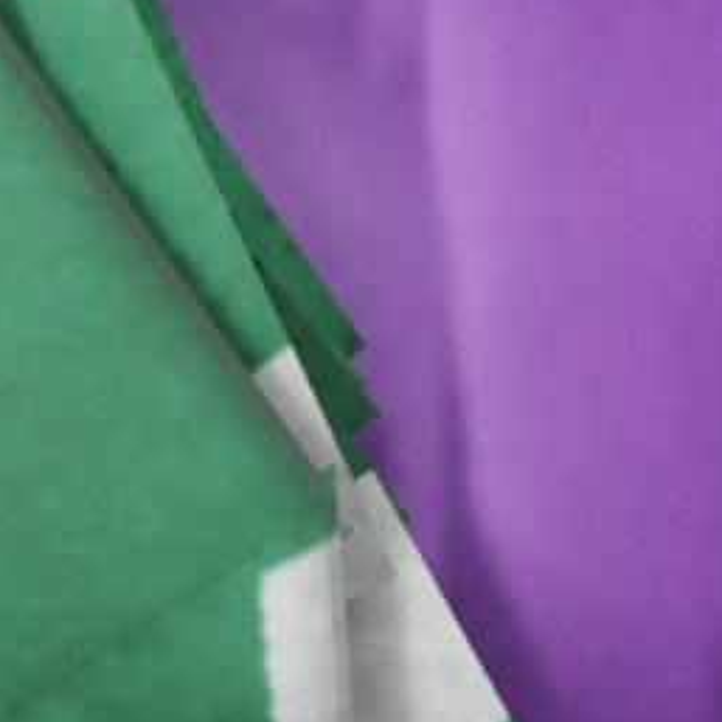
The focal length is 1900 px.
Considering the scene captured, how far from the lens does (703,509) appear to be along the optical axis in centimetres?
23.3

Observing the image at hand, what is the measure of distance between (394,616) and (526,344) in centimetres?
4.1

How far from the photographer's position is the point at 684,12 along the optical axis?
0.762 ft

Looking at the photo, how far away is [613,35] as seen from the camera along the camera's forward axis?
233mm

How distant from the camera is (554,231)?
0.766 feet

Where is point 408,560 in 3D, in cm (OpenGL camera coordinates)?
(0.5, -2.2, -21.2)

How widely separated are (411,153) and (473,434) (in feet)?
0.116

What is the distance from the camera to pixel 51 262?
16.4 cm

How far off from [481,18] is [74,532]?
0.088m

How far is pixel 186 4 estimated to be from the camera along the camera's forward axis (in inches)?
9.23

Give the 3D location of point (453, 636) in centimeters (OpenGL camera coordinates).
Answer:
(1.0, -3.1, -21.4)

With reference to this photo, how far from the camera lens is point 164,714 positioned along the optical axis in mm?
195

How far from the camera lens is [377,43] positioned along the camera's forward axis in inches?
9.20

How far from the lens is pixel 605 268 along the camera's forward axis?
0.233m

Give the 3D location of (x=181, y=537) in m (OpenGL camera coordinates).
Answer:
(-0.018, -0.017, -0.187)
